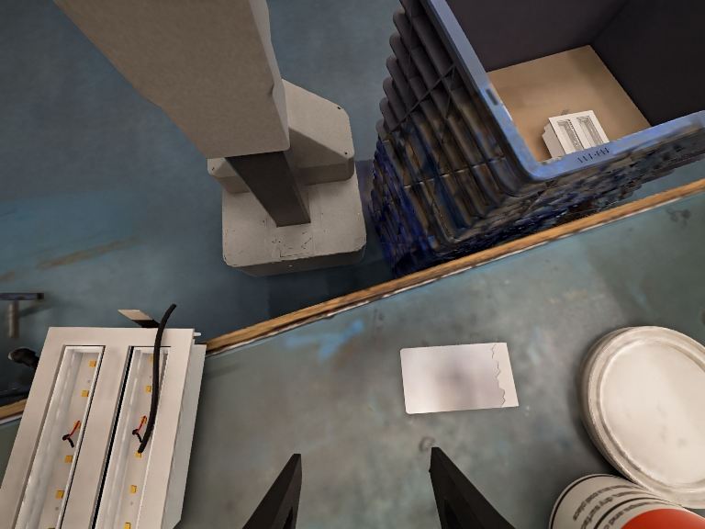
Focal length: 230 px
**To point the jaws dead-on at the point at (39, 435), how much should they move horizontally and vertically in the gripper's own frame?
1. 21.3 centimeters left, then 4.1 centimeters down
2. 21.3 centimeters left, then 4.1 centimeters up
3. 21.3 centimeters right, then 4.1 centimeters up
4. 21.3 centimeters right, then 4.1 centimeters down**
1

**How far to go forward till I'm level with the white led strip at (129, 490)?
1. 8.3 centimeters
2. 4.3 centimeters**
2

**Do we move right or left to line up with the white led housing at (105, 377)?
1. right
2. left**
2

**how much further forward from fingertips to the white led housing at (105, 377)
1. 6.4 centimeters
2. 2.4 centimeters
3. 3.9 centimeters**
1

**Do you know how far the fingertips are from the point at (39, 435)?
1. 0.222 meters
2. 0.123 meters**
1

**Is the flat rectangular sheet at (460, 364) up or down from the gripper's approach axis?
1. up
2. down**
2

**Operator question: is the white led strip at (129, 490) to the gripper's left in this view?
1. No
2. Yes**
2

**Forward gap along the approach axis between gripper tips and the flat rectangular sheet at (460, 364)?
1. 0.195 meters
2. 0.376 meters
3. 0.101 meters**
3

